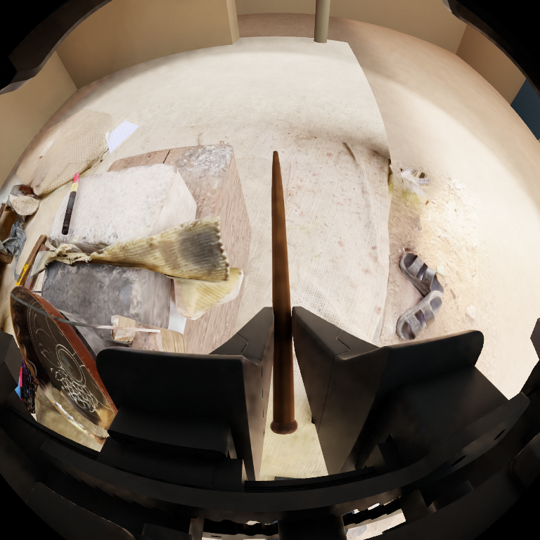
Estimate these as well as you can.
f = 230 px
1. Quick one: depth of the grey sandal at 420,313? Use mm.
Approximately 828 millimeters
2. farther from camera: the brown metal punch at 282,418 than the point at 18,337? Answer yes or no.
No
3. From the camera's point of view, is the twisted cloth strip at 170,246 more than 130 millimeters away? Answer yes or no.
Yes
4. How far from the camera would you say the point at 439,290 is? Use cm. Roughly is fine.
Approximately 87 centimeters
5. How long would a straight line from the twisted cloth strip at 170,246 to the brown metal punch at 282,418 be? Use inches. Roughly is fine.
Approximately 6 inches
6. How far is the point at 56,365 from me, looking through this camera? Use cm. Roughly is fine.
Approximately 18 centimeters
